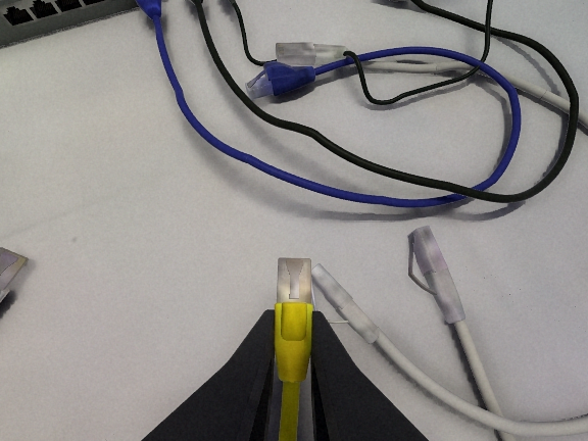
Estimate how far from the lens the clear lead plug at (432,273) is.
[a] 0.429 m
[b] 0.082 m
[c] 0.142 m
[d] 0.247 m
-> c
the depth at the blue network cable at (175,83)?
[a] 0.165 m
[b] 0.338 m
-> a
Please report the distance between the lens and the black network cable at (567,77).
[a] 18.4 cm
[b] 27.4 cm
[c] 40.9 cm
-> a
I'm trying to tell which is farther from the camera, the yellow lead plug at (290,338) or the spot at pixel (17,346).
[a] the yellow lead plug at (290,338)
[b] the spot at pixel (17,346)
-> b
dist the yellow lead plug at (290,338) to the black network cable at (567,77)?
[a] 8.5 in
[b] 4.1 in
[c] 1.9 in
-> a
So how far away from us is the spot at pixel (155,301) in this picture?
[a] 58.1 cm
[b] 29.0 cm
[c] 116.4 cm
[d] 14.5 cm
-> d
